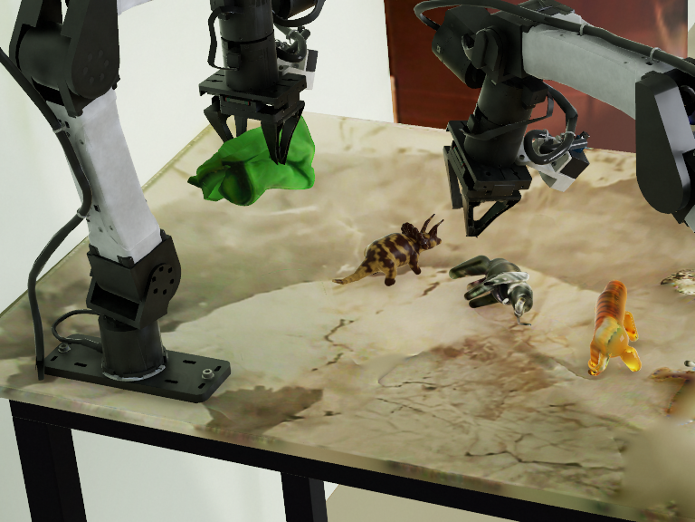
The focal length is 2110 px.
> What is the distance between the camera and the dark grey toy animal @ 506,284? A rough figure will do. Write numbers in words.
two hundred twenty-seven centimetres
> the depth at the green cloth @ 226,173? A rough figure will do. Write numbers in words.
two hundred twenty-three centimetres
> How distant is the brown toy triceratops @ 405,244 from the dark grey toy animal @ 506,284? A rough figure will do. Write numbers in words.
fourteen centimetres
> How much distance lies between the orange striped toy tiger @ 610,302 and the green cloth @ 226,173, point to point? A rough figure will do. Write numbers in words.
forty-two centimetres
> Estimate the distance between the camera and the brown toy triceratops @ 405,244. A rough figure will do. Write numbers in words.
two hundred thirty-five centimetres
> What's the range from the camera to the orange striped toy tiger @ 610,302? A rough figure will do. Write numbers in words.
two hundred nineteen centimetres
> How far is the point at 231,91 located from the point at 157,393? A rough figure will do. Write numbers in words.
thirty-three centimetres
